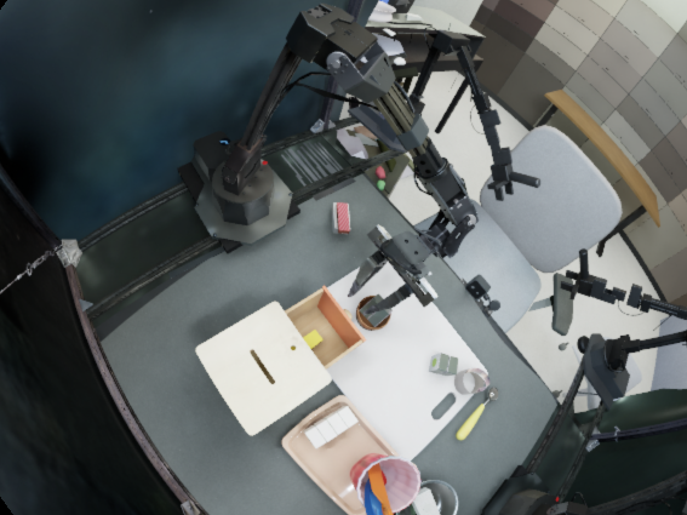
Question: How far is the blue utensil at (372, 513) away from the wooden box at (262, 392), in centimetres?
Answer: ~23.2 cm

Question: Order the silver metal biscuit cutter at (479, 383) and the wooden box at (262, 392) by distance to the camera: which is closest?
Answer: The wooden box

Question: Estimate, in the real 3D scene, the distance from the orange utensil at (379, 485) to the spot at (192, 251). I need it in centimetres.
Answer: ~54.3 cm

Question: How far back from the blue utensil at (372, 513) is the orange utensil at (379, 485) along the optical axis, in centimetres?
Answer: ~7.1 cm

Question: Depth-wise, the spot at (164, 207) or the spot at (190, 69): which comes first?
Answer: The spot at (190, 69)

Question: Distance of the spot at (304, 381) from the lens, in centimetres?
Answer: ~40.7 cm

